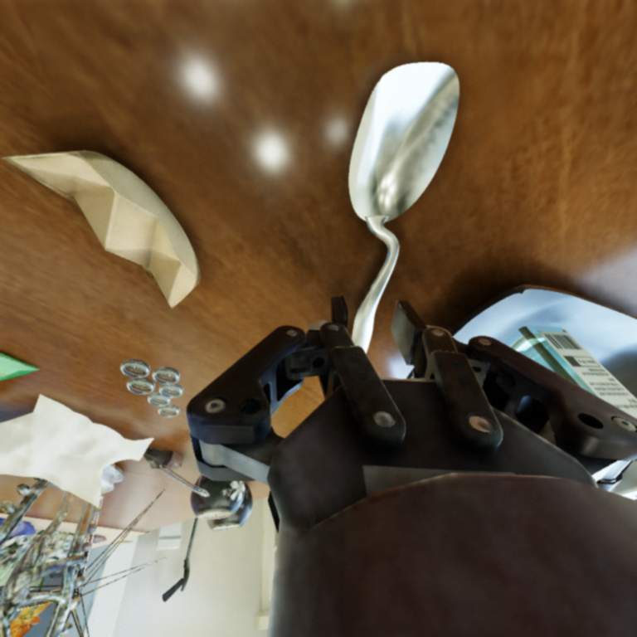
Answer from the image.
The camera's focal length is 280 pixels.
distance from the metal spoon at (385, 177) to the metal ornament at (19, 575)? 41.3 cm
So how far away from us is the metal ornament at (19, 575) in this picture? 23.9 cm
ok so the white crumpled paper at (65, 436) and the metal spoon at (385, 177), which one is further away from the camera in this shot The white crumpled paper
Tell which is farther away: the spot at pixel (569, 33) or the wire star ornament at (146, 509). The wire star ornament at (146, 509)
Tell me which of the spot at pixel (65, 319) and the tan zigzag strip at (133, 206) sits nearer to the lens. The tan zigzag strip at (133, 206)
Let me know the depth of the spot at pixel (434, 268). 17.0 cm
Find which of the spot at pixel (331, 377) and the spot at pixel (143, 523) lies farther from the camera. The spot at pixel (143, 523)
